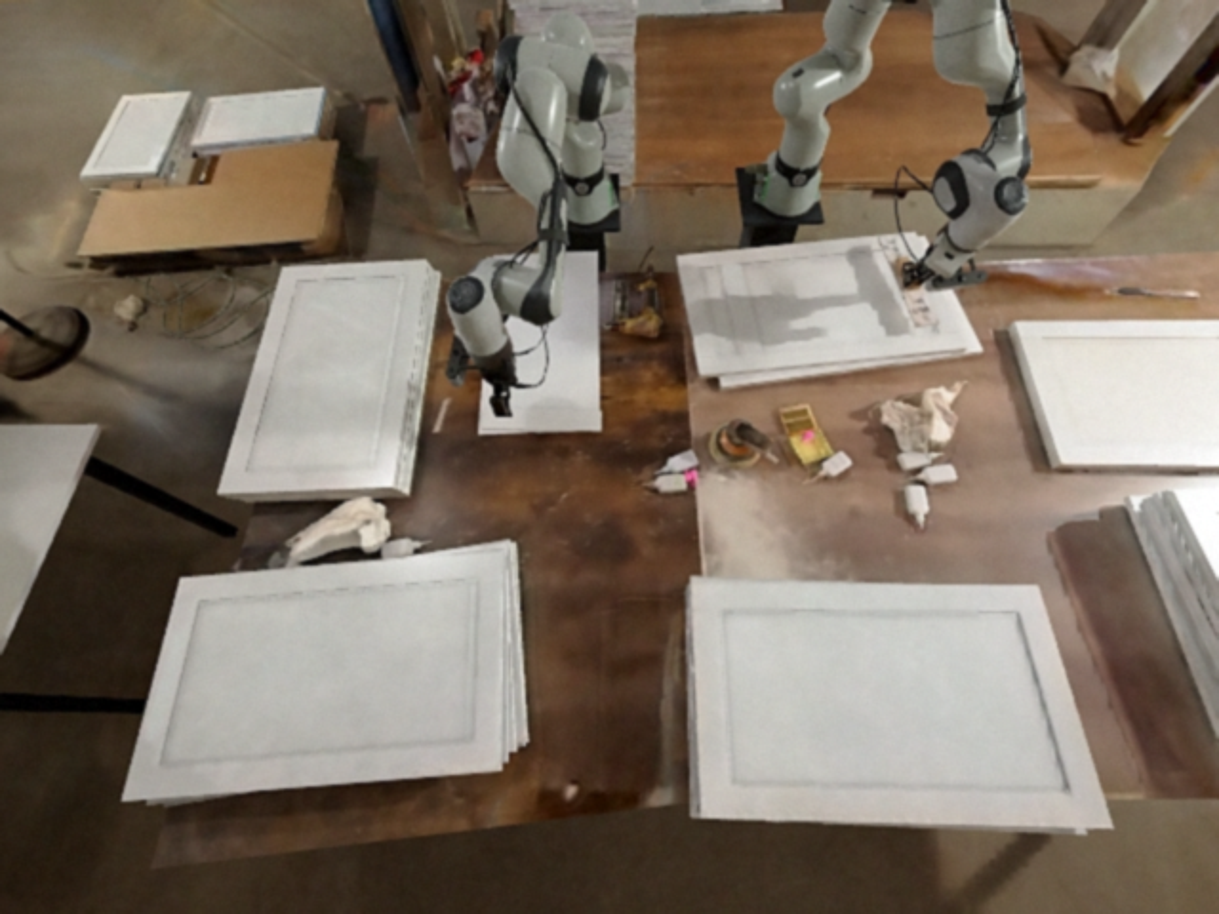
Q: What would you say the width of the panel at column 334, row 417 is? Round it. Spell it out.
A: forty centimetres
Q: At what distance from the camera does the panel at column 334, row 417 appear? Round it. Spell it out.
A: one hundred thirty-two centimetres
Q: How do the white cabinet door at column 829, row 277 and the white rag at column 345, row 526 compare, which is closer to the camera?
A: the white rag
